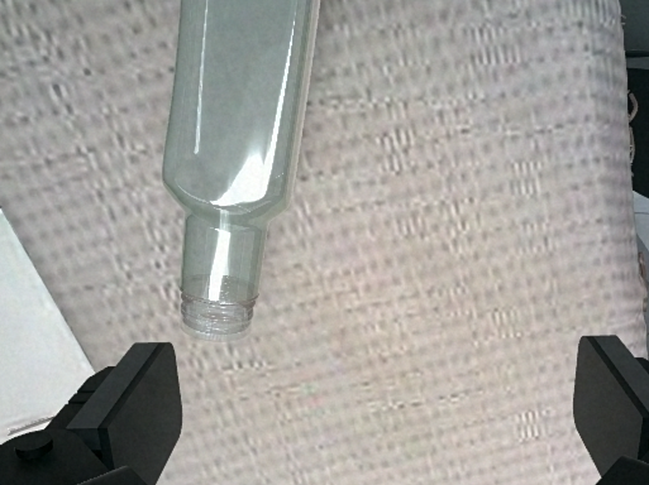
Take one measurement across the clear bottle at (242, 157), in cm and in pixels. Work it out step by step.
Real span: about 5.9 cm
Edges: (163, 149), (297, 164)
Apparent span = sqrt((297 - 163)^2 + (164 - 149)^2) = 135 px
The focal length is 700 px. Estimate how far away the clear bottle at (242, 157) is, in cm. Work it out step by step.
Depth = focal length * real span / apparent span = 700 * 5.9 / 135 = 30.6 cm
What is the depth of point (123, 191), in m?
0.368
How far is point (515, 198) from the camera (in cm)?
38.0
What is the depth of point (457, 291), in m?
0.397
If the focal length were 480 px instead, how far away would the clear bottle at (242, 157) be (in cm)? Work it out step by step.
Depth = focal length * real span / apparent span = 480 * 5.9 / 135 = 21.0 cm
